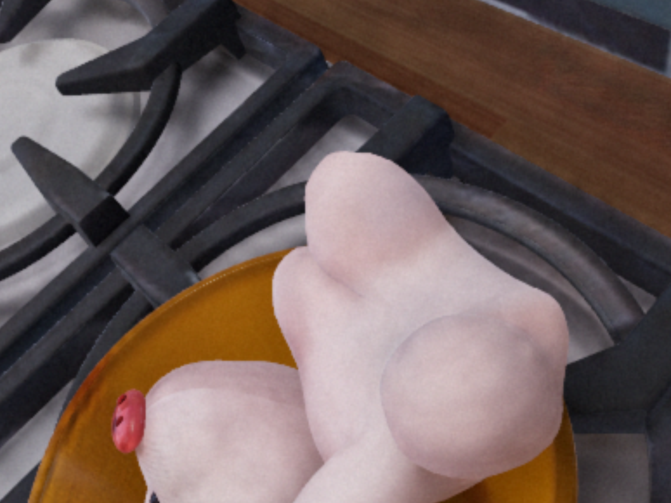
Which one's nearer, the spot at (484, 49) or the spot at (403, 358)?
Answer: spot at (403, 358)
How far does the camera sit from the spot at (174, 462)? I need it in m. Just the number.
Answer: 0.095
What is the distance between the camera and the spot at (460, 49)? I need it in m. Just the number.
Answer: 0.210
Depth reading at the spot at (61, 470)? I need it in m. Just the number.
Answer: 0.119
